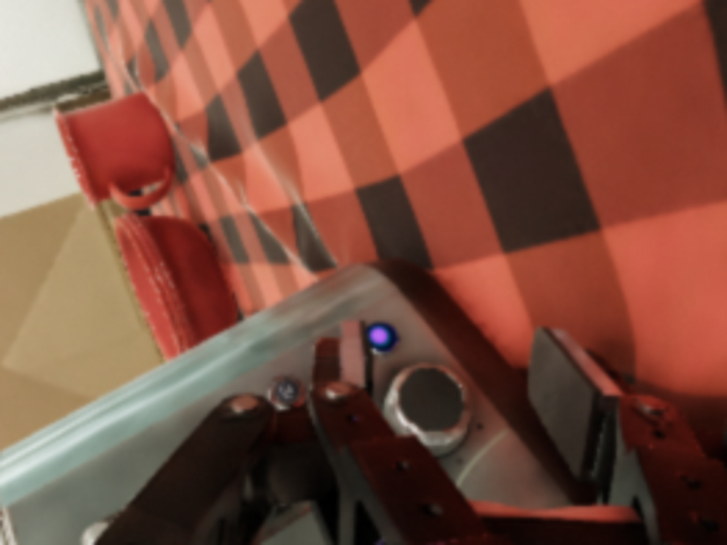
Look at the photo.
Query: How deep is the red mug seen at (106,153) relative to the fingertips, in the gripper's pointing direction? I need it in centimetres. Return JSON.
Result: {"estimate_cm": 33.7}
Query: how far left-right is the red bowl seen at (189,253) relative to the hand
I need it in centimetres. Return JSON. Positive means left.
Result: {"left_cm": 15.1}
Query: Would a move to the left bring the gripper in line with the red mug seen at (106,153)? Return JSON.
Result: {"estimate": true}
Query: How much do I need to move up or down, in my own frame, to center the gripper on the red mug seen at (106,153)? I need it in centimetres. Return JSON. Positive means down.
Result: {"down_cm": -1.0}
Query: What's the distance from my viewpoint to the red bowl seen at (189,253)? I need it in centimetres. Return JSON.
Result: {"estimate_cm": 49.1}
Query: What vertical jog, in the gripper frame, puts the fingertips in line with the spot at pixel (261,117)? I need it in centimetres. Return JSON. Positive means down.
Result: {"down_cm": -5.2}
